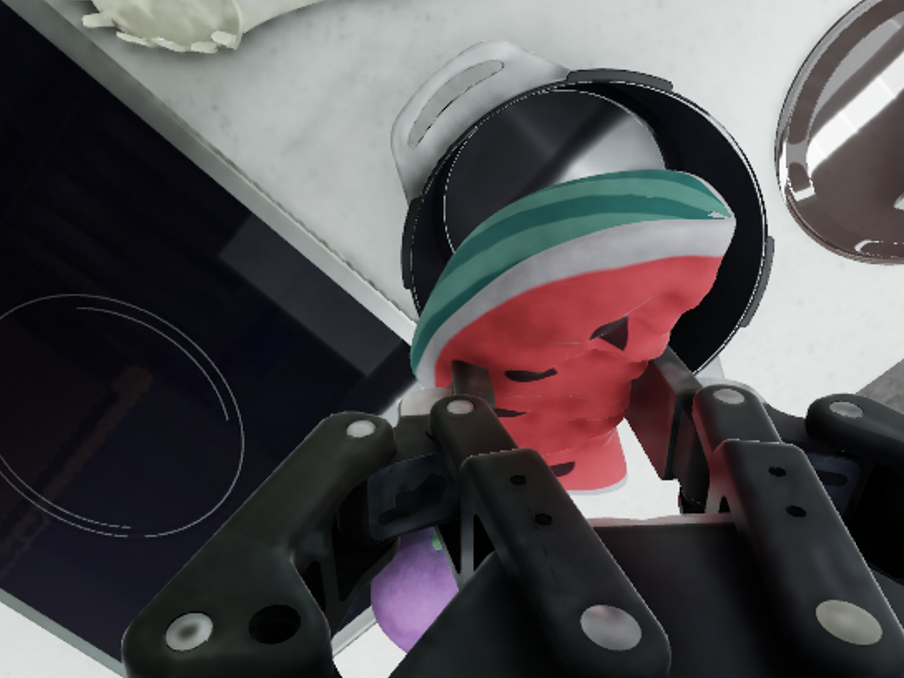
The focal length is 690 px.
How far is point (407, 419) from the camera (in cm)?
13.4
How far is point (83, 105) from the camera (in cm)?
28.6
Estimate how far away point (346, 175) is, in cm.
29.5
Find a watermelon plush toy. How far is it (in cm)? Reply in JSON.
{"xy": [625, 281], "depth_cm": 11.9}
